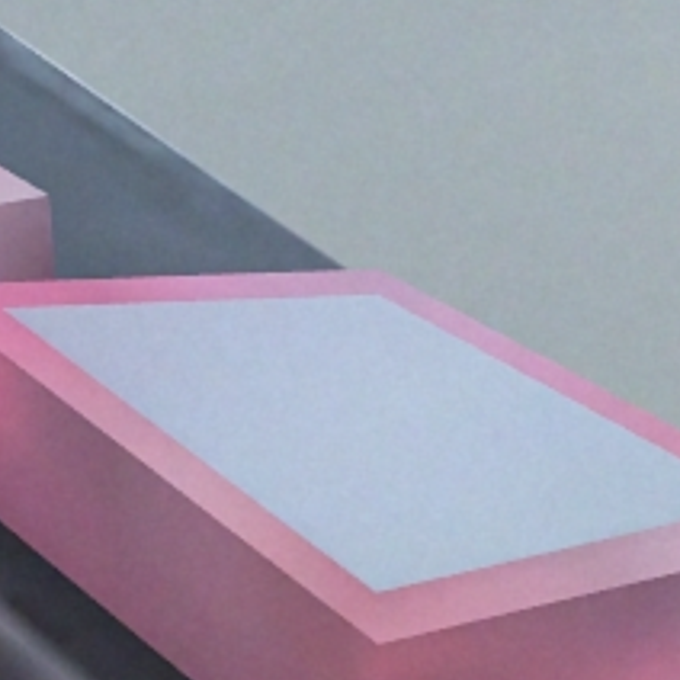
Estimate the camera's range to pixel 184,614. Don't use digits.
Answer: Forty-three centimetres.
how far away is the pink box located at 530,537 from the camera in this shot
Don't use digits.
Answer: Forty-one centimetres.
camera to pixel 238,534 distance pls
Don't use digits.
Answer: Forty-one centimetres.
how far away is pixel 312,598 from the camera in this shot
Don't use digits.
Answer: Forty centimetres.
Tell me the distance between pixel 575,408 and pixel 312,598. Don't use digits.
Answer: Five centimetres.
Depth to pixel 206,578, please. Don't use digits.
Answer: Forty-two centimetres.
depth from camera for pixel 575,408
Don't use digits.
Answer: Forty-three centimetres.
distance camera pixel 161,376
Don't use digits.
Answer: Forty-four centimetres.
